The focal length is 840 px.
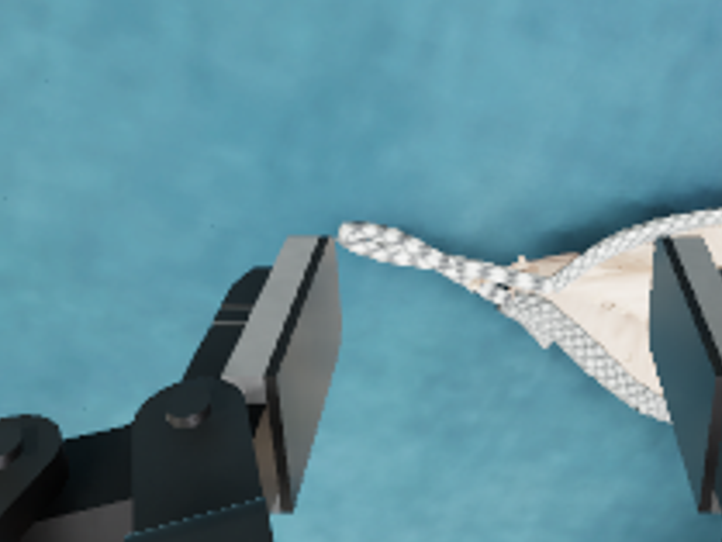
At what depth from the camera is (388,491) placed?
0.275 metres

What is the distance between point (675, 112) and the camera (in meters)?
0.209

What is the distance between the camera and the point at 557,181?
21.7 centimetres

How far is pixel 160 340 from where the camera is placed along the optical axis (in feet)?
0.751

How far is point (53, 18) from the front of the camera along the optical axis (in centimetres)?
17.8

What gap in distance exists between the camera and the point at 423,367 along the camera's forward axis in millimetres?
248

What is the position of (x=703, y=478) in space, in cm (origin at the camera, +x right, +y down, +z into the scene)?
(4.4, 2.6, 10.7)

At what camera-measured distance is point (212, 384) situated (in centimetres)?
10.5

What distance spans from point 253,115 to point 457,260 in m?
0.063

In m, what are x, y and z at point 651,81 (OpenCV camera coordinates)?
(0.075, -0.049, 0.203)

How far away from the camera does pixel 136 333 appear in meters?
0.227

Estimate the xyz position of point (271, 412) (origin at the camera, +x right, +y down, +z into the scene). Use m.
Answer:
(-0.010, 0.016, 0.110)

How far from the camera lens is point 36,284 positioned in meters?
0.214
